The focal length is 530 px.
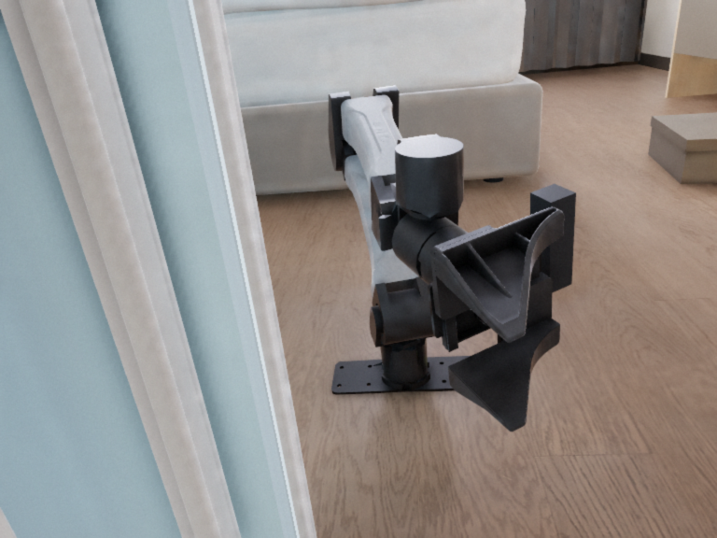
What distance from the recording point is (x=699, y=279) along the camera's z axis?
2.894 ft

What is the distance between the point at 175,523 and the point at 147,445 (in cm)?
4.9

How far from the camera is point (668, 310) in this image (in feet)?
2.651

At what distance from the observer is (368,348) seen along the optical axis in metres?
0.792

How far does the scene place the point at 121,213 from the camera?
0.538ft

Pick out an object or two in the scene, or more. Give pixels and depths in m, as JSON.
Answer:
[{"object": "shoebox", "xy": [668, 156], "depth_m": 1.387}]

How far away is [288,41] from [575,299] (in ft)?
2.946

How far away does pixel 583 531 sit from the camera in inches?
19.31

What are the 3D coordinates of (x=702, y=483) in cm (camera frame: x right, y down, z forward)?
(34.1, 21.2, 52.6)

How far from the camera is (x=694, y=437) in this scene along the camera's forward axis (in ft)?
1.900

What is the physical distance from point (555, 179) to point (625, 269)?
55.0cm

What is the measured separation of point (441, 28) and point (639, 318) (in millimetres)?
812

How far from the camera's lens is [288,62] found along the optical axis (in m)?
1.300

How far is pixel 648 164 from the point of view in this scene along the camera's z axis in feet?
4.827

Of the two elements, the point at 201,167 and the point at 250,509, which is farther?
the point at 250,509

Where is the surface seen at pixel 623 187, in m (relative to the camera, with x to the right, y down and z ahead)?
(0.662, -0.204, 1.326)

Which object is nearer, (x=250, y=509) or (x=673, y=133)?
(x=250, y=509)

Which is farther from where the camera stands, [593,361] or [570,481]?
[593,361]
